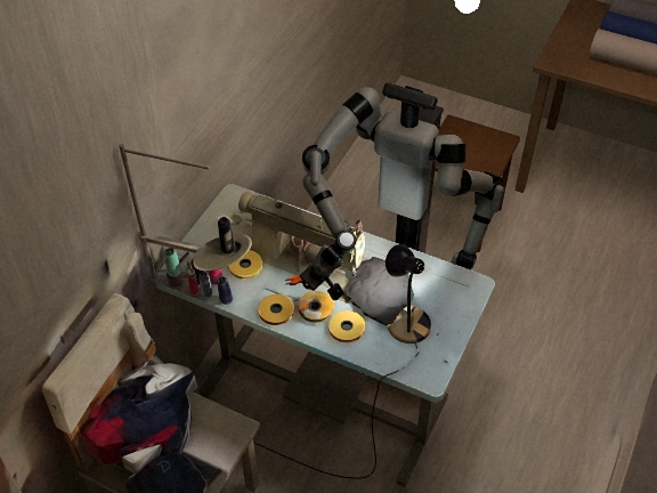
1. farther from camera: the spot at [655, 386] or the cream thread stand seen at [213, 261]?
That would be the spot at [655, 386].
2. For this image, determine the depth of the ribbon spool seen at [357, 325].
Roughly 10 ft.
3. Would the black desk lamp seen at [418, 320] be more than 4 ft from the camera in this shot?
yes
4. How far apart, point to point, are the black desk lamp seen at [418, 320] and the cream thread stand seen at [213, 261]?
About 2 ft, straight-line.
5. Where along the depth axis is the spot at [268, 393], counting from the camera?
It's 12 ft away.
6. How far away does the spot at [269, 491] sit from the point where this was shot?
Maybe 11 ft.
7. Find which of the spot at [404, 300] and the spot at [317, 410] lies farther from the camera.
The spot at [317, 410] is the farther one.
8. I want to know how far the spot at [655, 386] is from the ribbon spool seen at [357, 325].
Around 5 ft.
